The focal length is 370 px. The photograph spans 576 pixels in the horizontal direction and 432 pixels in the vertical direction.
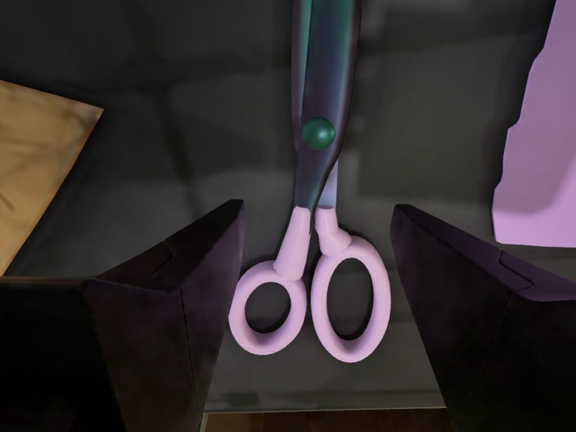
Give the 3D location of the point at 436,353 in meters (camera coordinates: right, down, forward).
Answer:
(0.034, 0.031, 0.084)

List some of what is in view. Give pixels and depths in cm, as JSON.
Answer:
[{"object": "pink handled scissors", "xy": [333, 47], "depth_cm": 11.0}]

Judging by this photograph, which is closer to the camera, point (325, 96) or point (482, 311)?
point (482, 311)

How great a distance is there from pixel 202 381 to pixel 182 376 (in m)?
0.013

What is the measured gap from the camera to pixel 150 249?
0.233 feet

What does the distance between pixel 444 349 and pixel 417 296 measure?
15 millimetres

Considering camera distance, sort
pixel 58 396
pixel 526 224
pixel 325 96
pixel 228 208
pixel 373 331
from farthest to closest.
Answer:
1. pixel 373 331
2. pixel 526 224
3. pixel 325 96
4. pixel 228 208
5. pixel 58 396

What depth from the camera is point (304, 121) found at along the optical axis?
12.3 cm

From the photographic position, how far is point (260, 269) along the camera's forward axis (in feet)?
0.504

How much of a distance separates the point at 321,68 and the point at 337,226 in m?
0.058

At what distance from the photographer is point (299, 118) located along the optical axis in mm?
123

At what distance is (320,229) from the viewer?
0.140m

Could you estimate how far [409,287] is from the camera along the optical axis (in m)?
0.096

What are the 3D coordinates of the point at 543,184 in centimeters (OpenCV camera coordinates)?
(8.8, -1.1, 12.8)

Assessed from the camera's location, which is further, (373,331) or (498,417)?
(373,331)

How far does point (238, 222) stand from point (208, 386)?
1.52 inches

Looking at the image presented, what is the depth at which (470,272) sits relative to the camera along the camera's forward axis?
0.231 feet

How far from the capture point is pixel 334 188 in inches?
5.31
